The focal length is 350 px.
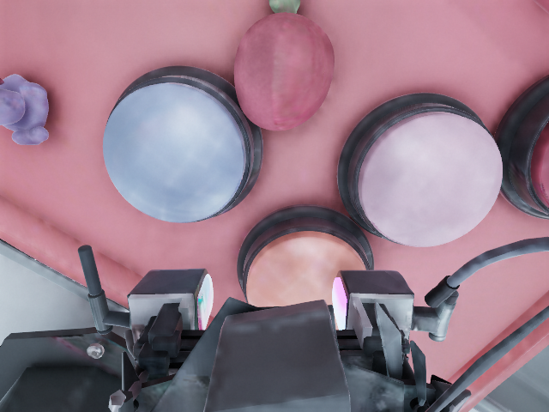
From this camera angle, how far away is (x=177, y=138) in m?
0.17

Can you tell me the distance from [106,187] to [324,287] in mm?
147

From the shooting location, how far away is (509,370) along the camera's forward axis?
0.25 meters

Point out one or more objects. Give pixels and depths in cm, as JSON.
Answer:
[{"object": "purple toy animal", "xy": [31, 115], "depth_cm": 19.0}, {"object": "red plush vegetable", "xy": [280, 93], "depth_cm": 15.8}, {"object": "blue button", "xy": [182, 170], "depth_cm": 17.4}, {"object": "pink button", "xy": [423, 185], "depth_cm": 17.5}]

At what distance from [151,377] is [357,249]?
0.13 m

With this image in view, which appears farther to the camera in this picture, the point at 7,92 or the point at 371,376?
the point at 7,92

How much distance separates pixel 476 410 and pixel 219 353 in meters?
0.30

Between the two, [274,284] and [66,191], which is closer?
[274,284]

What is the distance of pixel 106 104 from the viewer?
0.672ft

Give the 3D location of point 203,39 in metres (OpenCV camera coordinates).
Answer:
(-0.039, -0.091, 0.192)

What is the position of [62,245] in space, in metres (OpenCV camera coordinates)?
(-0.138, 0.025, 0.229)

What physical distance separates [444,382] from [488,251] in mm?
44

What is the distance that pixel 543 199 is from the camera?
0.19 metres

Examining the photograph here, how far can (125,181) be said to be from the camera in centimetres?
18.1

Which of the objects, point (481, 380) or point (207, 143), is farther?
point (481, 380)

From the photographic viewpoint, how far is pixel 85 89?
202 millimetres

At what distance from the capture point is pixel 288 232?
0.660 ft

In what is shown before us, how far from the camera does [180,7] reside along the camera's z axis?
7.37 inches
